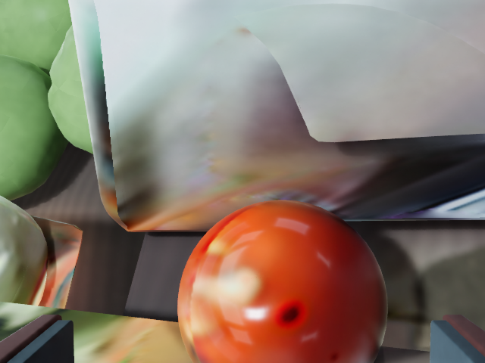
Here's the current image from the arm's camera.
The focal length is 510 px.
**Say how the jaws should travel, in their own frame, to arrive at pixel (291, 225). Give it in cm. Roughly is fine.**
The fingertips will meet pixel (291, 225) after a gripper-frame move of 1 cm to the right, 3 cm up and 1 cm forward.

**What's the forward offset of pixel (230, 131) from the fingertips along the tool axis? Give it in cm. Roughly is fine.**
Something like 1 cm.

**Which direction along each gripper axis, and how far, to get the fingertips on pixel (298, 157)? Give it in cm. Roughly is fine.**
1 cm to the right, 4 cm up and 2 cm forward to reach pixel (298, 157).

